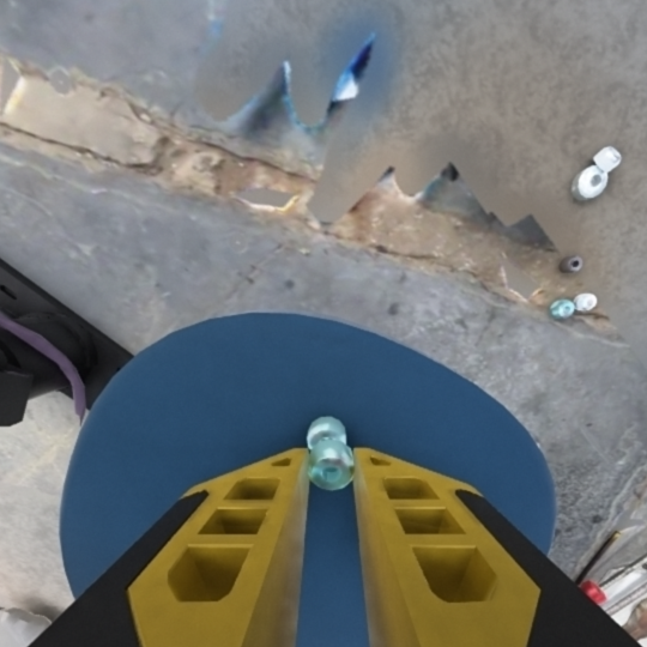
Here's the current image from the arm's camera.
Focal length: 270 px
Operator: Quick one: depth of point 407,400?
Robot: Around 4.1 in.
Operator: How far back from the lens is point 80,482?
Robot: Roughly 4.3 in from the viewpoint.
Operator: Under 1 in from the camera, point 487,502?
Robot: No.
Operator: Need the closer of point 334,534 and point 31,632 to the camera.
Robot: Point 334,534 is nearer the lens.
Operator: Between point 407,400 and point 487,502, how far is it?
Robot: Estimated: 2.1 in.
